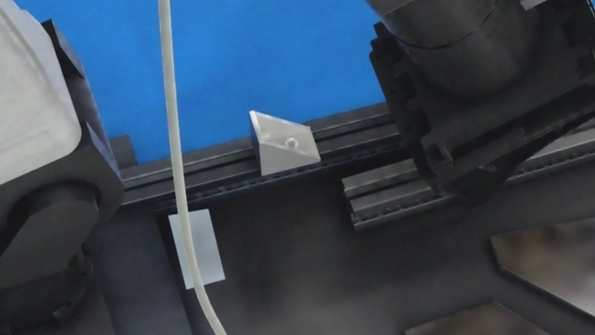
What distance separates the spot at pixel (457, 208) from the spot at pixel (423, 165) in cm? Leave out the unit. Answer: 9
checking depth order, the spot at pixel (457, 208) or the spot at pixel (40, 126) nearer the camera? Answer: spot at pixel (40, 126)
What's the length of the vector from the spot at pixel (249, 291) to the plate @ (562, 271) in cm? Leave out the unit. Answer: 15
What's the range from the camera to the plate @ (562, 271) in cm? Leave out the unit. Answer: 141
